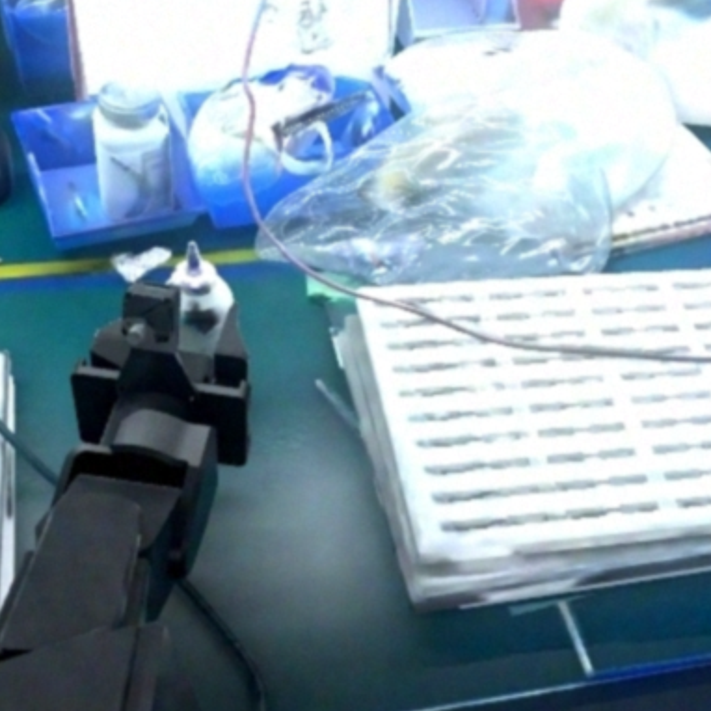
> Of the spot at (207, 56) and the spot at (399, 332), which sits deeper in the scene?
The spot at (207, 56)
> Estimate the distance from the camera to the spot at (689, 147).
About 102 centimeters
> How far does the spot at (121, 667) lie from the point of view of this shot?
About 38 centimeters
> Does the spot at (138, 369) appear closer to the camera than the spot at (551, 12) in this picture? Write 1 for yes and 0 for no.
1
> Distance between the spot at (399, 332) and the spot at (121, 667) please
About 42 centimeters
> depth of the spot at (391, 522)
About 68 centimeters
